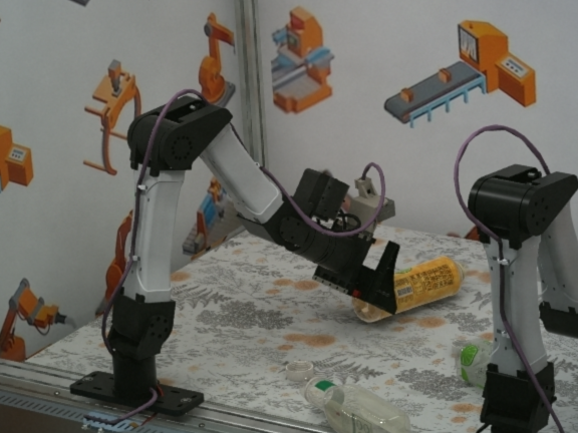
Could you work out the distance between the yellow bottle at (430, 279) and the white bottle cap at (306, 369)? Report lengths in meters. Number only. 0.30
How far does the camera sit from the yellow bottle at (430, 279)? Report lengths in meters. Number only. 4.05
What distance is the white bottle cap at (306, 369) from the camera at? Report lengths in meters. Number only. 3.87
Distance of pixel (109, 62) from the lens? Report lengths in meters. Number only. 4.15
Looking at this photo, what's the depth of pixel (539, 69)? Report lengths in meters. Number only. 4.18
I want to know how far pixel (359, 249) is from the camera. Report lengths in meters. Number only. 3.95
